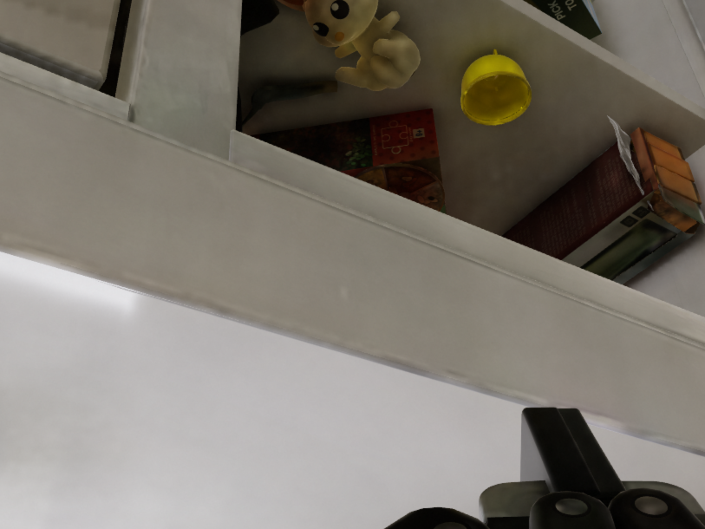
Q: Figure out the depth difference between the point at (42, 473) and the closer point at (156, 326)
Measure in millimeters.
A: 91 mm
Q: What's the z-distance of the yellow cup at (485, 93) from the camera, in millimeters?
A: 720 mm
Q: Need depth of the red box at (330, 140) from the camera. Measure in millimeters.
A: 739 mm
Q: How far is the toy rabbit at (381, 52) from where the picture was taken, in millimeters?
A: 627 mm
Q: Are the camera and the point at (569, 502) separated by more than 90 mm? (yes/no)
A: yes
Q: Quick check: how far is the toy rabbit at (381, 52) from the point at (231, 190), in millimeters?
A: 351 mm
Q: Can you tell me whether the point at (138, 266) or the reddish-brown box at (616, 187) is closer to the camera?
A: the point at (138, 266)
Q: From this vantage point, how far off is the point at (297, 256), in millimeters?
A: 309 mm
